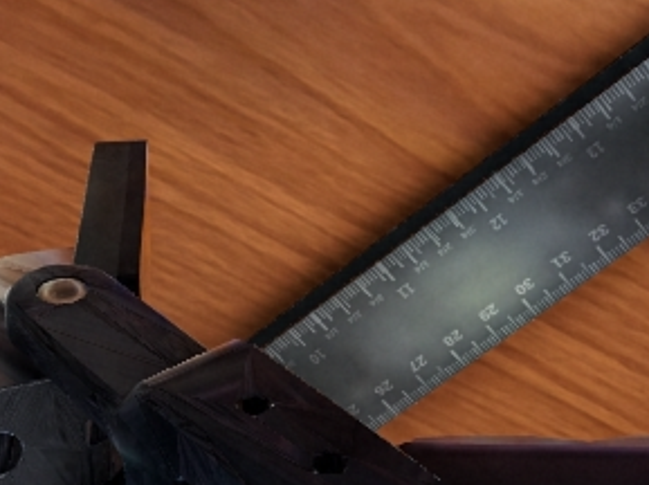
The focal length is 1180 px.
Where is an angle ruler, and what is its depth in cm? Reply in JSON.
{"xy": [376, 371], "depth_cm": 27.1}
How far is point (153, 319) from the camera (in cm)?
11.0
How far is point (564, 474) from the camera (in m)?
0.094
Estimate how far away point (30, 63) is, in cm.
24.7
